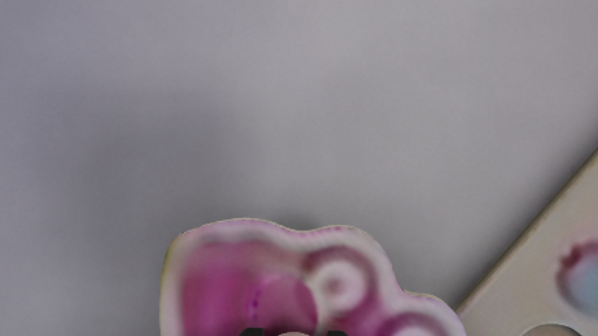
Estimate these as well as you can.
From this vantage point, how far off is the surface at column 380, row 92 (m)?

~0.17 metres

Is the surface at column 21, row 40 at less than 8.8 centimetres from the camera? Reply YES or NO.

NO

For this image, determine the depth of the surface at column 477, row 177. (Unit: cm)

~17 centimetres

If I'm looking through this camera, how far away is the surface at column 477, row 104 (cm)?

~17 centimetres

